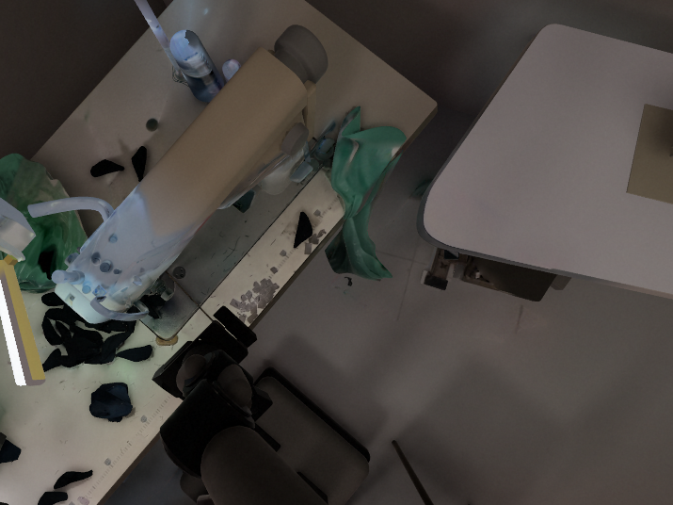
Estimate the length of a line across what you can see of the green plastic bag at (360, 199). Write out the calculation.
True size ≈ 30.6 cm
Opposite edges: (353, 274), (368, 129)
Apparent size = sqrt((368 - 353)^2 + (274 - 129)^2) = 146 px
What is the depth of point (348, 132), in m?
0.640
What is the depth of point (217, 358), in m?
0.353
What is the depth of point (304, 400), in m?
1.251
